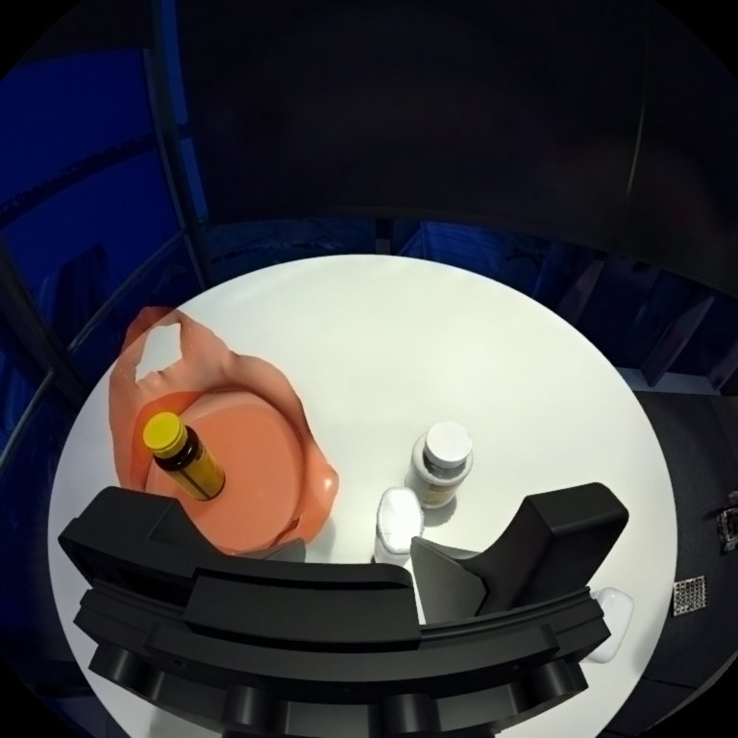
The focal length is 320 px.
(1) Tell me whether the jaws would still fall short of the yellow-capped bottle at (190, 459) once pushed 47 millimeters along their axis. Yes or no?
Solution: Yes.
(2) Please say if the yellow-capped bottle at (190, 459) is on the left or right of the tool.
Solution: left
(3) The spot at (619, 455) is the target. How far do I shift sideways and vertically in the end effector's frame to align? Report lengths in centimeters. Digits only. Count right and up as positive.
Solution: (35.0, -9.2)
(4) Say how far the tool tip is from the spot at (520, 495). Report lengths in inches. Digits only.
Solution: 9.6
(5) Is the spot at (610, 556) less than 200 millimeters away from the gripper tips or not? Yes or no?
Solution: No.
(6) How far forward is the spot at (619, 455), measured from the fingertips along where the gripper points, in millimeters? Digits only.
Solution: 158
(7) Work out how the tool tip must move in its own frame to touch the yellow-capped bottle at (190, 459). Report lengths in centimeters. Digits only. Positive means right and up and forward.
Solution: (-14.9, -2.9, 10.5)
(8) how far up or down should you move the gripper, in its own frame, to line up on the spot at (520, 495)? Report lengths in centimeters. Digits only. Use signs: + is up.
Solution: -10.5
